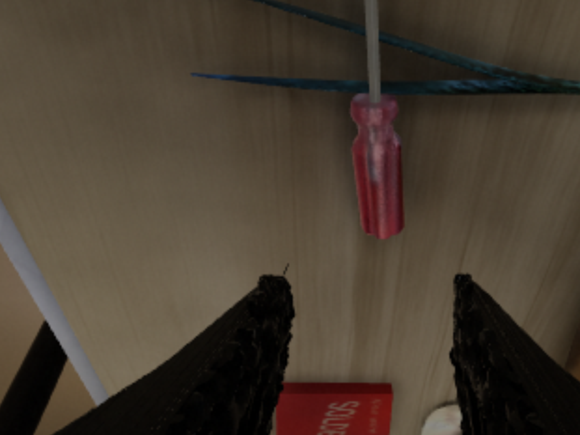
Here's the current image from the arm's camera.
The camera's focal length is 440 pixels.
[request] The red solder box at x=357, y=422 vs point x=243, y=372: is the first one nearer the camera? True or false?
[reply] False.
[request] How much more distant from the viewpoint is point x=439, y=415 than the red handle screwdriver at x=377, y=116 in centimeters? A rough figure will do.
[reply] 16
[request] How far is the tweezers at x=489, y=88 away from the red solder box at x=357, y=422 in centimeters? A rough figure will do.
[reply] 21
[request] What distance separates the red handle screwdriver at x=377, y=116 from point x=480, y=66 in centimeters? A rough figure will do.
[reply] 3
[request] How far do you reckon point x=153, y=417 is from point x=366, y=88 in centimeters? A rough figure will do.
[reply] 9
